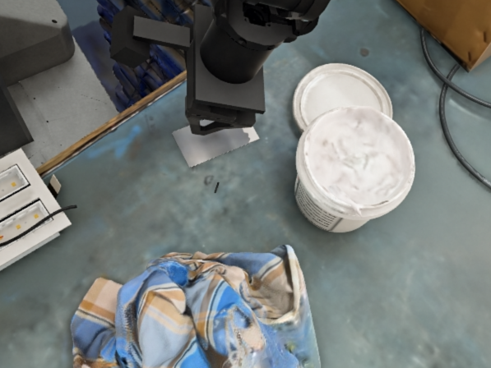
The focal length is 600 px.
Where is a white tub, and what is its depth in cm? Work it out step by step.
Position in the image: (349, 163)
Edges: (354, 105), (354, 230)
Size in pixels = 230 - 105 = 125 px
Real size ≈ 14.0 cm
Depth = focal length × real size / size in pixels = 600 × 14.0 / 125 = 67.2 cm
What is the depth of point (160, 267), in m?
0.555
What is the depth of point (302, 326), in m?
0.571
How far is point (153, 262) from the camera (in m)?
0.574
